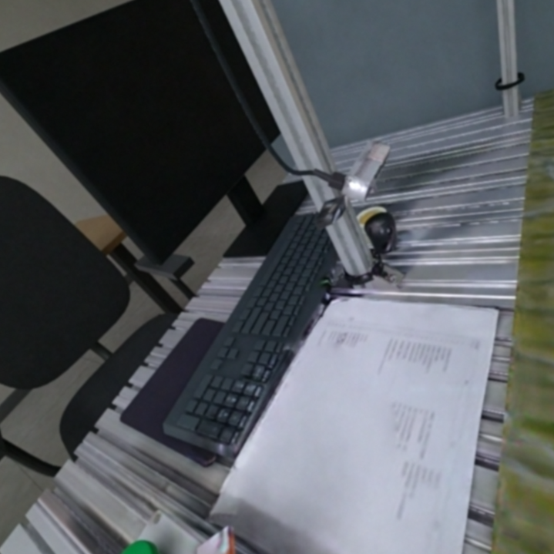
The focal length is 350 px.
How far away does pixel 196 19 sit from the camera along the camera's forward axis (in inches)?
24.83

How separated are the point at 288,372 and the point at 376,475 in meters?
0.156

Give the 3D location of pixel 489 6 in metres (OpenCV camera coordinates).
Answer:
(0.378, -0.480, 0.602)

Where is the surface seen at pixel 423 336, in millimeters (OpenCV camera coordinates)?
(163, 66, 383)

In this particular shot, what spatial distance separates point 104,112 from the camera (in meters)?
0.504

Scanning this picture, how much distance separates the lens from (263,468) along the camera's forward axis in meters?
0.360

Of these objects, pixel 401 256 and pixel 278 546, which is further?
pixel 401 256

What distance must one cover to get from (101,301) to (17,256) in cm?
26.0

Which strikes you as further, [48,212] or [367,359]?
[48,212]

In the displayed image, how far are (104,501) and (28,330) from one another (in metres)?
0.801

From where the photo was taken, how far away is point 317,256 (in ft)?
1.830

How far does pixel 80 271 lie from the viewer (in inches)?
43.61

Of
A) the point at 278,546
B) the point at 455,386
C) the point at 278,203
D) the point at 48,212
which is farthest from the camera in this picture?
the point at 48,212

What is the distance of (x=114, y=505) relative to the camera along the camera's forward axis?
419 millimetres

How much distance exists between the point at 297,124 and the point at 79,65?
349 millimetres

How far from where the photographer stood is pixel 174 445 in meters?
0.437

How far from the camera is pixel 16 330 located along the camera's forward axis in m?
1.012
